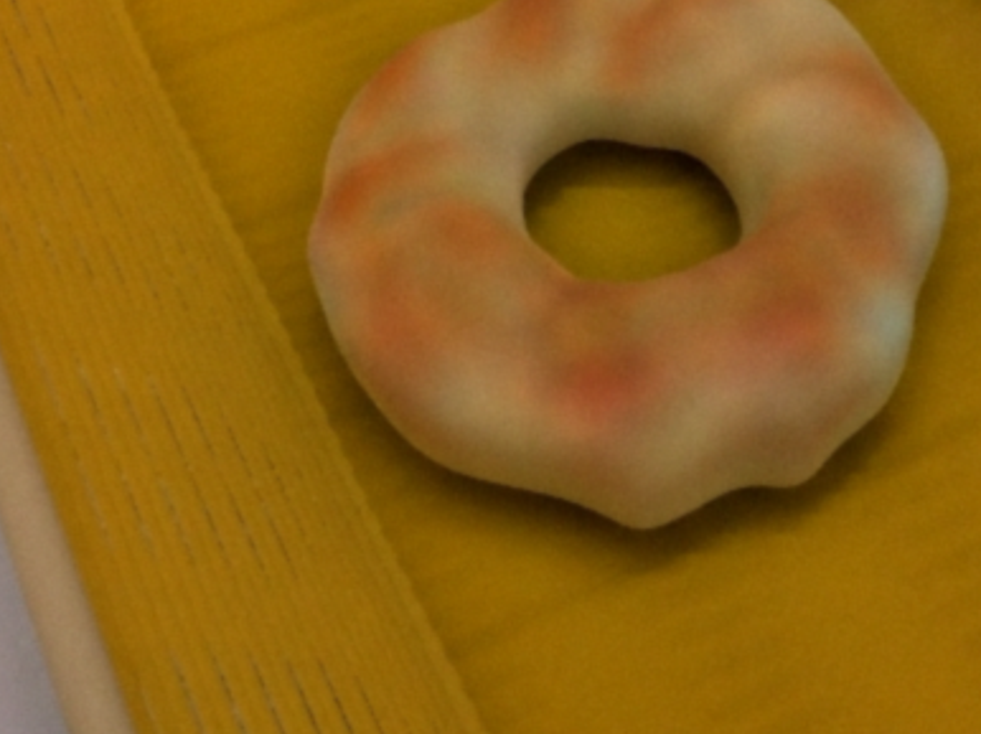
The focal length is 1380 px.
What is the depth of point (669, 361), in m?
0.20
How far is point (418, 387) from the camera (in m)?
0.21
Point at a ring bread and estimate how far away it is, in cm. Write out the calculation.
Location: (829, 217)
Opposite edges: (330, 149), (914, 309)
Size in the image = sqrt((914 - 330)^2 + (309 - 149)^2) = 606 px
Actual size ≈ 9.9 cm
Distance = focal length * actual size / size in the image = 1380 * 9.9 / 606 = 22.5 cm
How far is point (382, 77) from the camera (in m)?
0.24
